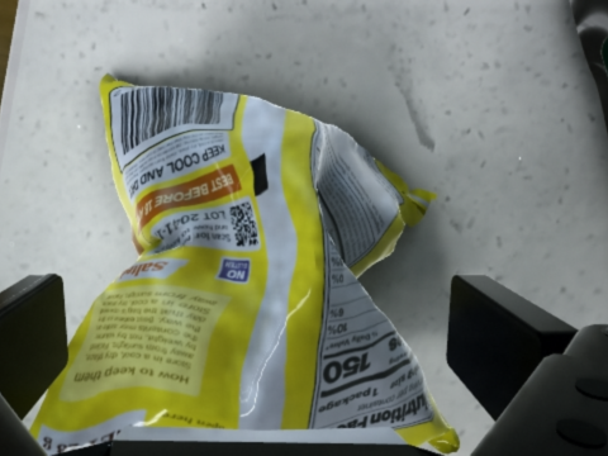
- Looking down the gripper's axis, how far ahead of the tips is pixel (180, 60), in millimeters?
= 79
- Shift needed to aim at pixel (180, 60), excluding any forward motion, in millimeters?
= left by 29, up by 68
- What's the vertical misalignment between the gripper heading and pixel (440, 70), seen in the wrist cam, in millimeters?
= up by 64
- tcp to pixel (440, 70) along the approach axis, how far
Give it in millimeters.
= 78
- To get the tool pointing straight at pixel (195, 76), which way do I go and by how much, in millimeters?
= left by 23, up by 62
- how much further does the gripper need to advance to be level with pixel (195, 76)
Give it in millimeters.
= 79
